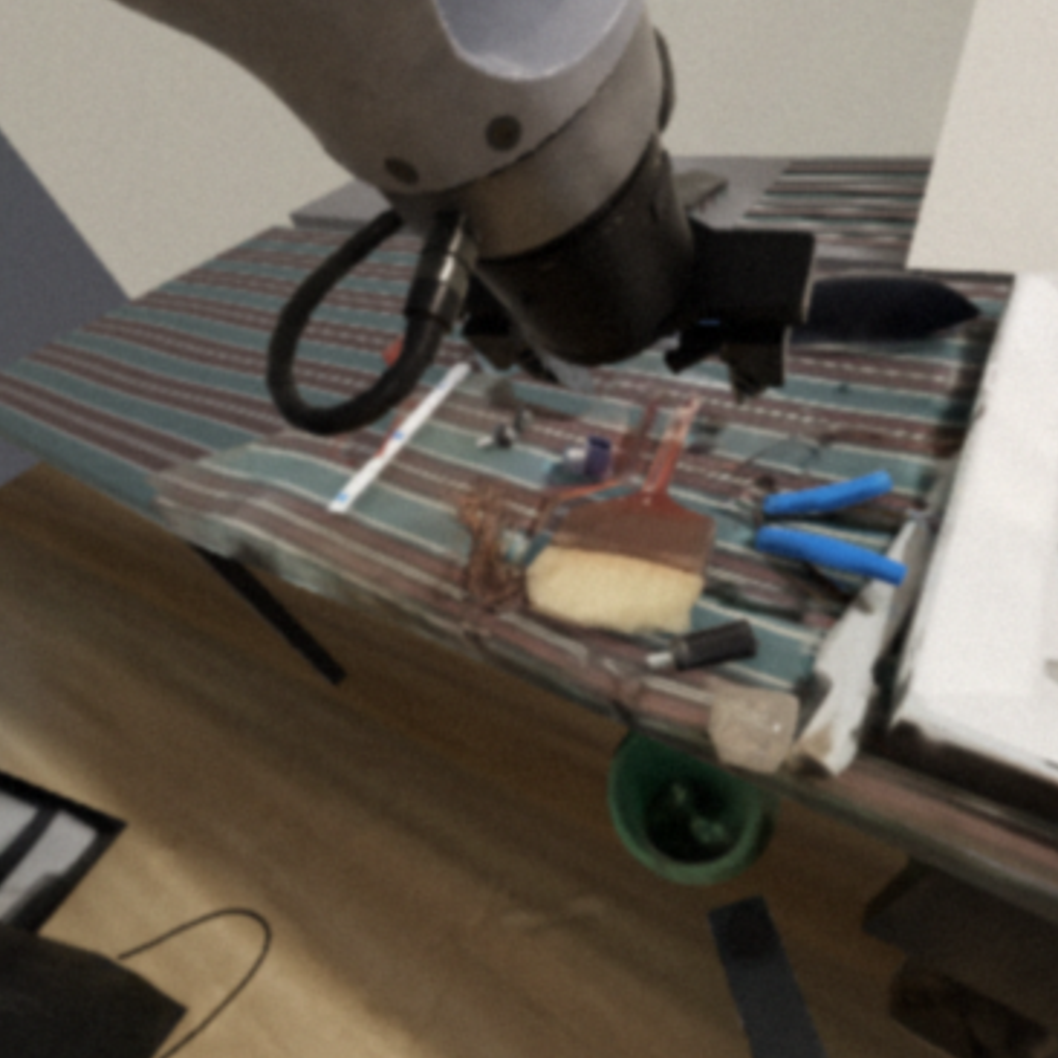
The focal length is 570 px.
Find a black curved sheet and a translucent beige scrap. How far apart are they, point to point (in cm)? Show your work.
Black curved sheet: pixel (891, 296), depth ≈ 44.8 cm
Translucent beige scrap: pixel (735, 729), depth ≈ 26.9 cm
Gap in the image plane ≈ 32.5 cm
Depth gap = 44.8 - 26.9 = 17.9 cm
Total distance = √(gap in the image plane² + depth gap²) = √(32.5² + 17.9²) = 37.1 cm
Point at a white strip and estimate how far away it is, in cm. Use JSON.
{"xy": [362, 481], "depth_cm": 46.1}
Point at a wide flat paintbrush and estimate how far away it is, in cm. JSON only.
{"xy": [634, 553], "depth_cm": 34.8}
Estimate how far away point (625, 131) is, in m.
0.127
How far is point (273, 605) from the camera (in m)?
1.158
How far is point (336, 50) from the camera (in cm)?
8.9
